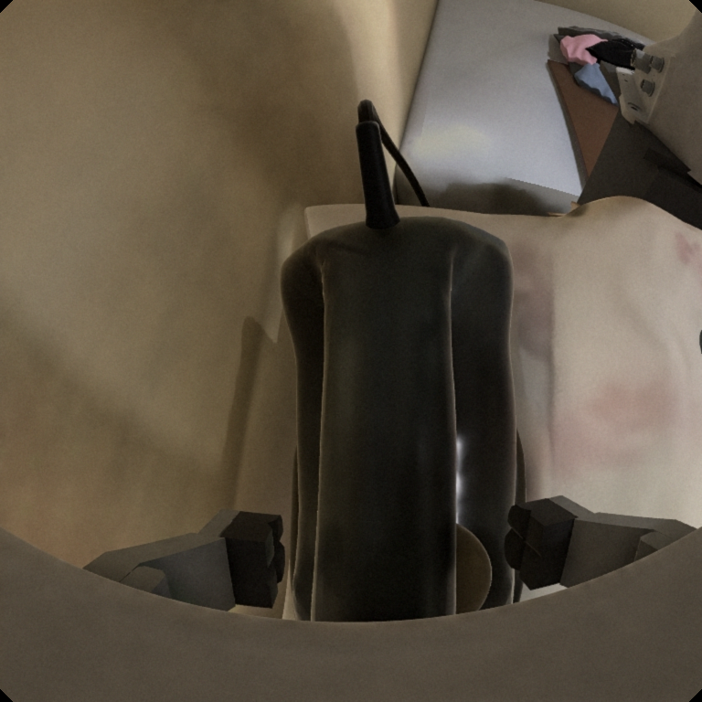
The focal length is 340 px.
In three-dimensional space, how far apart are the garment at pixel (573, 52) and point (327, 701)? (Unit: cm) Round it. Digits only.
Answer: 121
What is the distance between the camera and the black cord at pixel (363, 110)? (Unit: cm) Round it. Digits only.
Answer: 10
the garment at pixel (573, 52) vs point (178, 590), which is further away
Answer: garment at pixel (573, 52)
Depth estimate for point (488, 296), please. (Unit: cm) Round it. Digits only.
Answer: 12
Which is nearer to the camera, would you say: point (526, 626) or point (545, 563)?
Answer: point (526, 626)
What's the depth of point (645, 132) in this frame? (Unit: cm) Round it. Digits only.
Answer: 17
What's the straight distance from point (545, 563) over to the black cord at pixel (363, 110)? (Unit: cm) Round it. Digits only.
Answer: 15
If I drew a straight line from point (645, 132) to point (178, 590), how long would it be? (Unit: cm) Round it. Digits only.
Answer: 39
